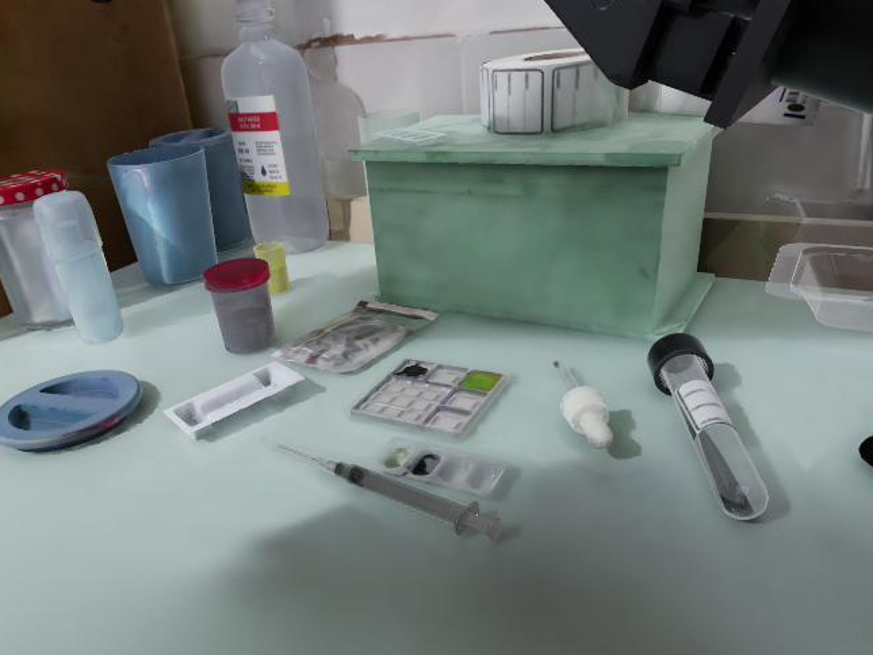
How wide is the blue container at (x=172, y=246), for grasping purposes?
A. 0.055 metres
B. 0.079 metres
B. 0.079 metres
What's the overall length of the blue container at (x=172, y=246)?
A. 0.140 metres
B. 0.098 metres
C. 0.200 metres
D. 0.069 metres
A. 0.140 metres
